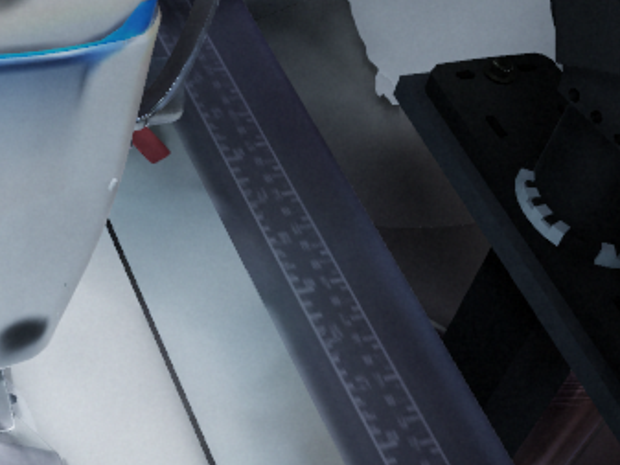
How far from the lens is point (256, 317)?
1.680 feet

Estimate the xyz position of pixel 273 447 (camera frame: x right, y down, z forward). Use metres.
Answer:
(-0.013, 0.078, 0.472)

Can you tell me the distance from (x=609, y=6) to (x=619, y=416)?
0.522ft

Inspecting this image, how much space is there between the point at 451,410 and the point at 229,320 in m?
0.092

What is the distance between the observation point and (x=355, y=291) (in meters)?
0.535

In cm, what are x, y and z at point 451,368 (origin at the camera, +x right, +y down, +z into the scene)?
(5.5, 5.3, 52.0)

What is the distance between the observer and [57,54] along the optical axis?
29.2cm

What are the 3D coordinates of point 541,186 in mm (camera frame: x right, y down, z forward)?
(98, -19, 570)

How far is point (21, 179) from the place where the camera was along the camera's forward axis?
31.5 cm

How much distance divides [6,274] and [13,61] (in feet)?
0.244

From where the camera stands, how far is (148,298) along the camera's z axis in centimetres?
50.4

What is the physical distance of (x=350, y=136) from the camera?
32.10 inches

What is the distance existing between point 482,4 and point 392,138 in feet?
0.417

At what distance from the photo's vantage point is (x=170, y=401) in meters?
0.473

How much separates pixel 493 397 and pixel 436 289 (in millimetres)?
256

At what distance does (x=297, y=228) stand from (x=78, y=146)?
240mm

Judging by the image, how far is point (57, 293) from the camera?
1.174ft

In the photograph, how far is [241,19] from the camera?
0.639 metres
